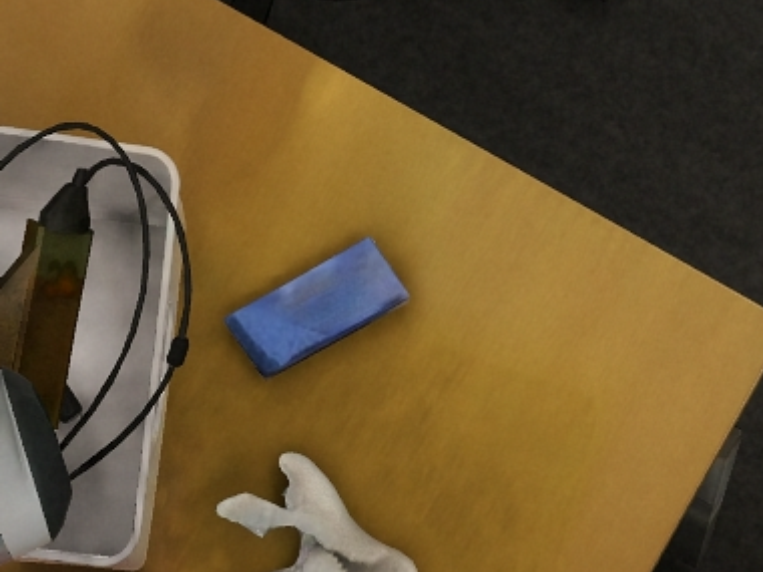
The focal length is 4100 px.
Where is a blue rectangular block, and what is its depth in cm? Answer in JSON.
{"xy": [288, 310], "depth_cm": 285.8}
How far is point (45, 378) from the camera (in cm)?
263.5
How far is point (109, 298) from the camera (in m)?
2.88
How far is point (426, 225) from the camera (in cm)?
289.2
